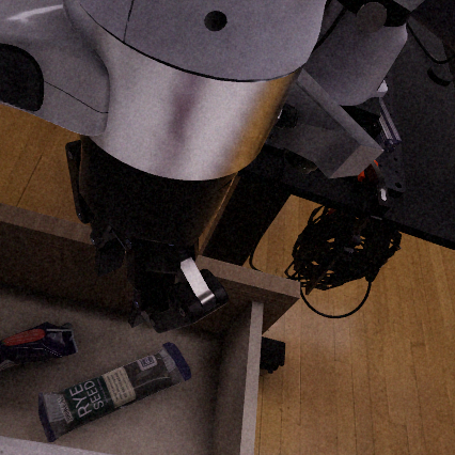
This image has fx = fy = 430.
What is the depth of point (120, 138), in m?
0.153
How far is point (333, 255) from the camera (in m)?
0.614
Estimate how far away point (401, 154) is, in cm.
62.2
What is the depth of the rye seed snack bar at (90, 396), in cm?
41.3
